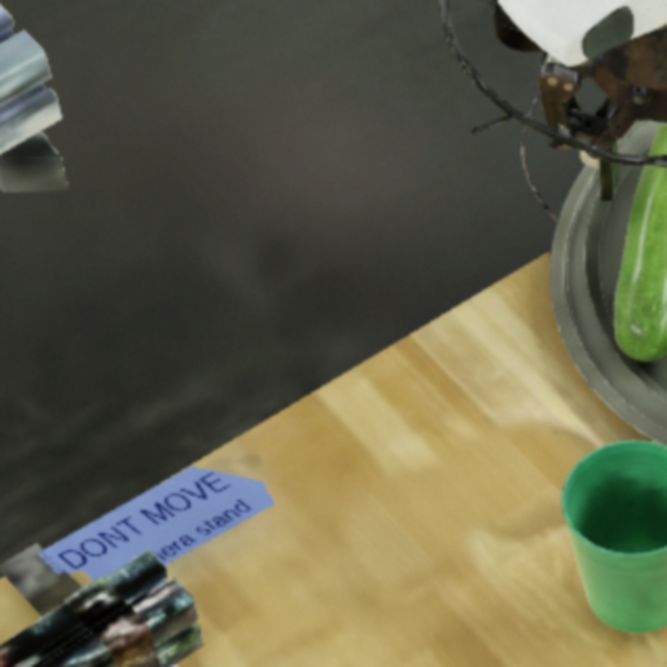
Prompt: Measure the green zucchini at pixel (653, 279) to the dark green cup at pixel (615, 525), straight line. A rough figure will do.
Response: Around 16 centimeters.

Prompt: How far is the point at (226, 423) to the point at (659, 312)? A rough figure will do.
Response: Around 104 centimeters.

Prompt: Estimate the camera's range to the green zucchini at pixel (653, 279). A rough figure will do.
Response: The depth is 194 centimeters.

